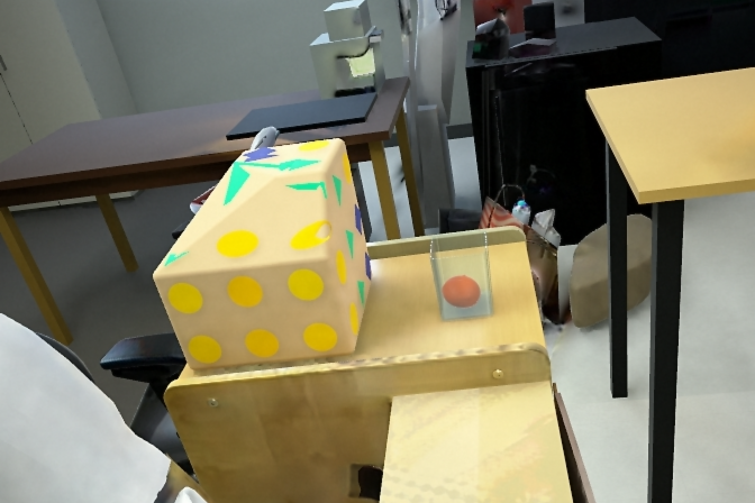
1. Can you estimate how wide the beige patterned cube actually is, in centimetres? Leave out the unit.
23.0
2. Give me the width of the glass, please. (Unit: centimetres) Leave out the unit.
5.8
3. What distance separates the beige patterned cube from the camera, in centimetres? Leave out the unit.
66.2
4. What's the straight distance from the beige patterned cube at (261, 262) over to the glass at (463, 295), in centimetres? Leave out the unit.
20.9
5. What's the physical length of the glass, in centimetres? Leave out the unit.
9.6
